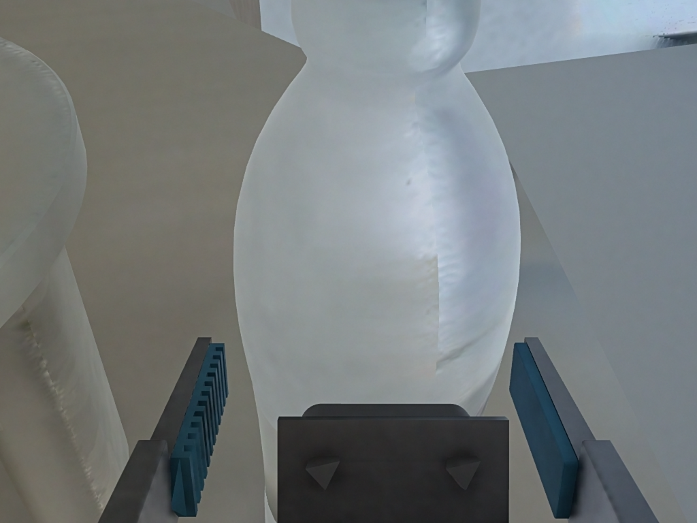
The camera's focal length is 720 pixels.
Input: Which one is less deep in the scene, the surface at x=143, y=450 or the surface at x=409, y=29? Use a full sentence.
Output: Looking at the surface at x=143, y=450 and the surface at x=409, y=29, the camera sits closer to the surface at x=409, y=29.
Input: Estimate how far from the lens the surface at x=106, y=400 is. No need to be exact. Use a full sentence.
Output: The picture puts the surface at x=106, y=400 at a depth of 0.25 m.
Input: distance from the surface at x=274, y=198 to the surface at x=9, y=242? No need to be exact. Use a full sentence.
Output: The 3D distance between the surface at x=274, y=198 and the surface at x=9, y=242 comes to 0.05 m.
Input: The surface at x=274, y=198 vs the surface at x=1, y=453: is the first one nearer the camera? Yes or no?
Output: Yes
